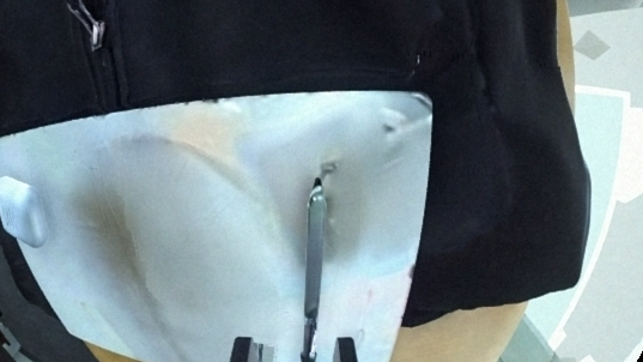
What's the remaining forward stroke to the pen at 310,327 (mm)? Approximately 26 mm.
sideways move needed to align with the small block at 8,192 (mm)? Left by 180 mm.
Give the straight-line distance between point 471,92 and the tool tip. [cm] Approximately 12.9 cm.
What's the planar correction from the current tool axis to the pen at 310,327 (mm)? Right by 8 mm; down by 18 mm.
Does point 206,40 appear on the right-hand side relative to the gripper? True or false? False.
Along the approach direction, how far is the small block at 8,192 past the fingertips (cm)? Approximately 2.0 cm.
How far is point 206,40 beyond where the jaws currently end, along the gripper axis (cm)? Approximately 3.9 cm.
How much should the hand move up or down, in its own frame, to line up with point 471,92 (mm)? Up by 101 mm.
